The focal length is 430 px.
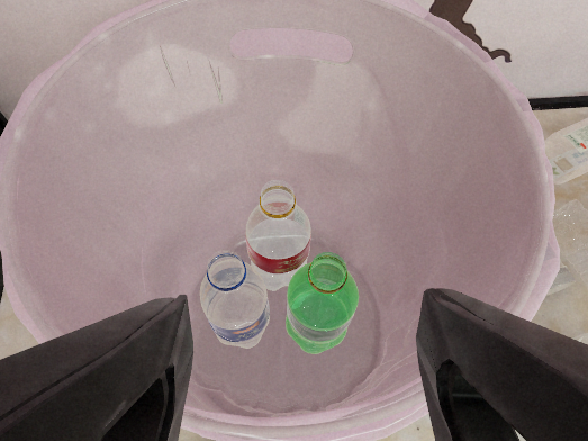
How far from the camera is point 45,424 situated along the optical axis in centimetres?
3.5

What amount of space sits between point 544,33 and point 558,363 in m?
0.688

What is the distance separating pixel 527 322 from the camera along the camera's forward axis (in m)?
0.054

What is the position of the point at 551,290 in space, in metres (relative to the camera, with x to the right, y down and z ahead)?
(0.278, 0.077, 0.454)

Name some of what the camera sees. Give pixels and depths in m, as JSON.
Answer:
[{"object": "green plastic bottle", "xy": [317, 329], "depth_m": 0.341}, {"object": "clear ribbed plastic bottle", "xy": [575, 242], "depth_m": 0.471}]

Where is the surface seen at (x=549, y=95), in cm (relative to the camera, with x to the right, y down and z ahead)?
(40.9, -19.9, 68.8)

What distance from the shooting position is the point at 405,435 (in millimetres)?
409

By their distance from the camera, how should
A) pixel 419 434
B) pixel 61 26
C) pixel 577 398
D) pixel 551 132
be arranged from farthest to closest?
1. pixel 551 132
2. pixel 61 26
3. pixel 419 434
4. pixel 577 398

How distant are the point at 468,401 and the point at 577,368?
0.028 metres

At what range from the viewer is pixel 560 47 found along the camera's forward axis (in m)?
0.612

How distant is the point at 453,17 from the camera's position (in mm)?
553

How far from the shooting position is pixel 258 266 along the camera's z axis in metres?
0.408

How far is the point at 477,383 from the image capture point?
0.051 m

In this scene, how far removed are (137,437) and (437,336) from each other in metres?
0.048

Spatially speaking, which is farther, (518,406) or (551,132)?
(551,132)

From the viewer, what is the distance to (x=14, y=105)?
0.577 meters

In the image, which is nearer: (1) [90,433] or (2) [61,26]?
(1) [90,433]
